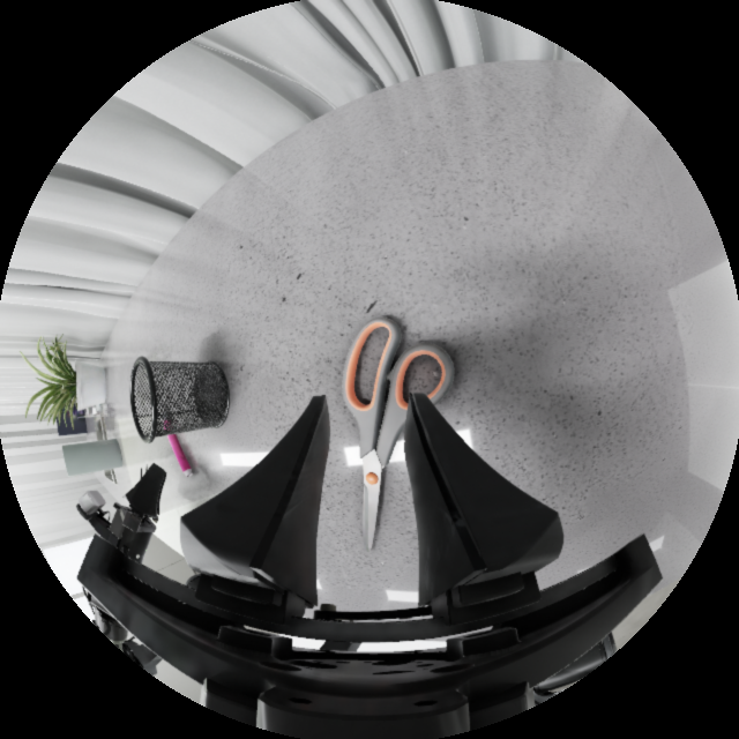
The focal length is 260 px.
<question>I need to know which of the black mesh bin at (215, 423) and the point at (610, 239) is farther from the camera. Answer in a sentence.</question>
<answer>I think the black mesh bin at (215, 423).</answer>
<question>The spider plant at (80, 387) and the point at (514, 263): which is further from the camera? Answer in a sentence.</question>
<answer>I'd go with the spider plant at (80, 387).</answer>
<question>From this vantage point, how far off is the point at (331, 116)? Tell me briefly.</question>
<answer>Approximately 21.6 cm.</answer>
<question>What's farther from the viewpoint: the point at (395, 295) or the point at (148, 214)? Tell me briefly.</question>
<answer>The point at (148, 214).</answer>
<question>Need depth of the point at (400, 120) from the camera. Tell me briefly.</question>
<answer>Approximately 18.2 cm.</answer>
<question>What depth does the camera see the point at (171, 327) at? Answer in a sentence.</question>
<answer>Its depth is about 33.0 cm.</answer>
